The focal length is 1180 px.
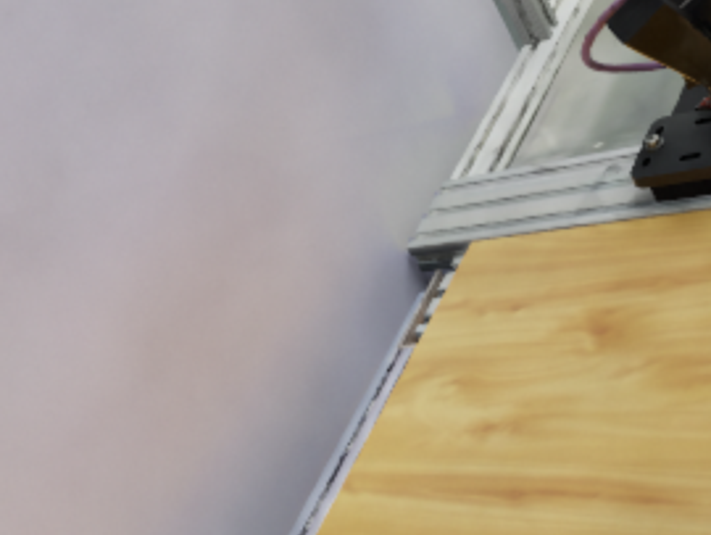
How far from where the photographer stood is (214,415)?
2.737ft

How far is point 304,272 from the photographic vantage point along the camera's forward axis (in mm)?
925

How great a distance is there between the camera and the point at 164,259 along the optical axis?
2.668 ft

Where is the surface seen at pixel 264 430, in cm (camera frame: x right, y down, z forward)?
(-6.8, 12.2, 87.2)

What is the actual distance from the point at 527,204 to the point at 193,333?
1.020ft

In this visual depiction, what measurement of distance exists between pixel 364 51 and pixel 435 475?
0.395 metres

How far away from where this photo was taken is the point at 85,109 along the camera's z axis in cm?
77.4

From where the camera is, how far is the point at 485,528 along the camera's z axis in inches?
28.57

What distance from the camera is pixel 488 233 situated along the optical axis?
0.974m

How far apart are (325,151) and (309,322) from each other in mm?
141

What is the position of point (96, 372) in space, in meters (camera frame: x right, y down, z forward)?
(-0.168, 0.068, 0.757)

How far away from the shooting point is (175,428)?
0.804 m

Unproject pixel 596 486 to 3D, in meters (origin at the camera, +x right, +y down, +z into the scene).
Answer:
(0.146, 0.132, 0.705)

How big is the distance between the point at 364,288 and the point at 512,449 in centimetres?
25.6

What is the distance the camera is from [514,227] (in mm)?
959

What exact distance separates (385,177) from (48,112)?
347 mm

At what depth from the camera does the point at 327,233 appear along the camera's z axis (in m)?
0.952
